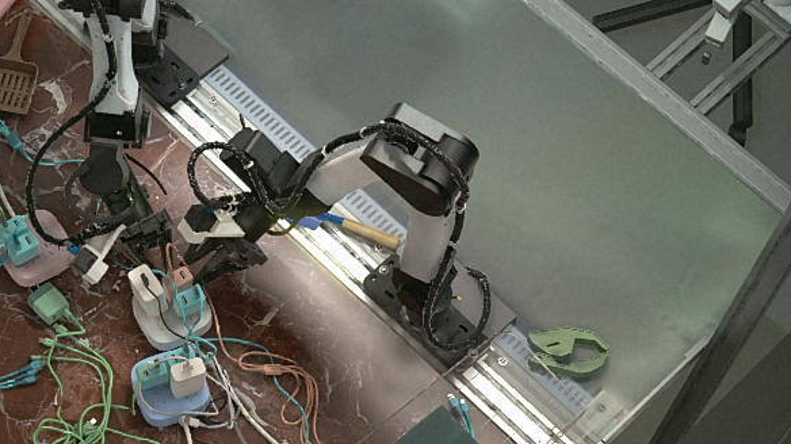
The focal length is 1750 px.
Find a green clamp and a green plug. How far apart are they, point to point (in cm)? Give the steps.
Green clamp: pixel (551, 340), depth ≈ 250.8 cm
Green plug: pixel (52, 302), depth ≈ 249.7 cm
Difference in the image plane ≈ 71.8 cm
Depth difference = 250.8 − 249.7 = 1.1 cm
Total distance = √(difference in the image plane² + depth difference²) = √(71.8² + 1.1²) = 71.8 cm
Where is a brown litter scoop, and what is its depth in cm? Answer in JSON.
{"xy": [27, 69], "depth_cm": 267.6}
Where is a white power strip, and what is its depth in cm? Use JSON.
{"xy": [156, 325], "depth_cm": 248.5}
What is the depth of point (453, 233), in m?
2.30
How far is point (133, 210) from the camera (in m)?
2.44
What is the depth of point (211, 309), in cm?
249.6
